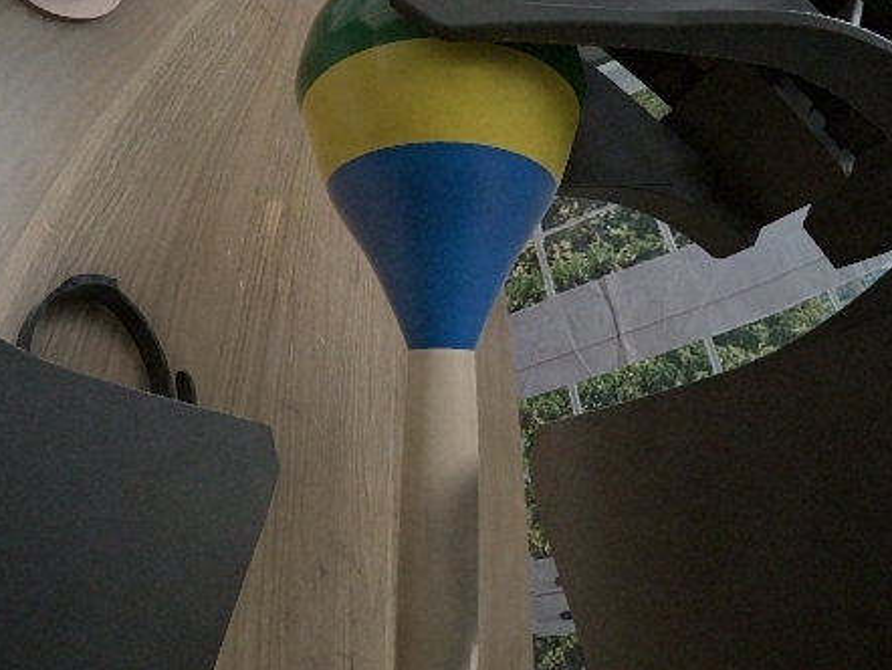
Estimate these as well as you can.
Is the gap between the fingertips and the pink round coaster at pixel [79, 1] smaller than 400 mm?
yes
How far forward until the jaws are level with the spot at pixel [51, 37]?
147 mm
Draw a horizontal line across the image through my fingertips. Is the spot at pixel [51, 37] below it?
no
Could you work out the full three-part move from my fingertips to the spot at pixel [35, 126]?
162 mm left, 62 mm up, 115 mm forward
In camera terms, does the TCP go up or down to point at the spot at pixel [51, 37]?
up
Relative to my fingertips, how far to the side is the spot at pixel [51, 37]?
174 mm left
